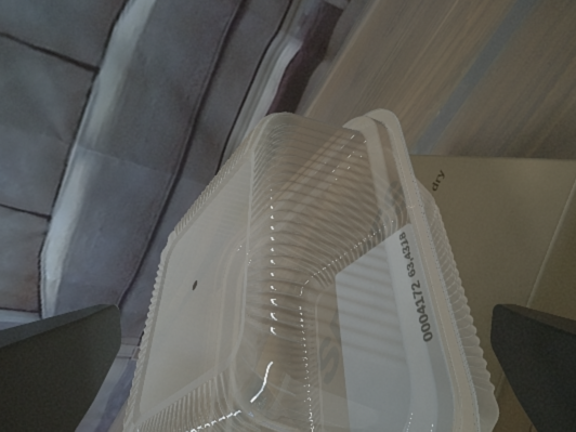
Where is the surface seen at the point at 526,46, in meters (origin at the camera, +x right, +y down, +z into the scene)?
(0.167, -0.119, 0.287)

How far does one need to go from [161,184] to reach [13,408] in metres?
0.510

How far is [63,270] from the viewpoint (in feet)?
1.914

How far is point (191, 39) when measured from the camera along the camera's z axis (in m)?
0.516

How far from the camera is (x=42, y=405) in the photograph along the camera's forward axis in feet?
0.243

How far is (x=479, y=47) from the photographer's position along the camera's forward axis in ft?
1.074

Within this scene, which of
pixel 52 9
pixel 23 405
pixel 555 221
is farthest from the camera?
pixel 52 9

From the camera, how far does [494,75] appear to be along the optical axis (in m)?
0.302

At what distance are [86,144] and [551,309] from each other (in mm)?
503

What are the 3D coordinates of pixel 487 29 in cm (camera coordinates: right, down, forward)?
(15.9, -14.8, 32.6)

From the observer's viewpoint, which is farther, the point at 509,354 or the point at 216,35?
the point at 216,35

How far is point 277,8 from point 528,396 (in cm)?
51.0

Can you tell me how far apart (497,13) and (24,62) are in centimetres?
46.9

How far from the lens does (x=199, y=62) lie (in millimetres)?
529

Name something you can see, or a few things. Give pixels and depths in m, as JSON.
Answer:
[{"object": "clear clamshell container", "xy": [302, 237], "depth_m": 0.112}]

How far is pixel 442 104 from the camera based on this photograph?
0.339m

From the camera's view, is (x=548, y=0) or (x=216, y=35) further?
(x=216, y=35)

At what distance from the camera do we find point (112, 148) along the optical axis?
518 mm
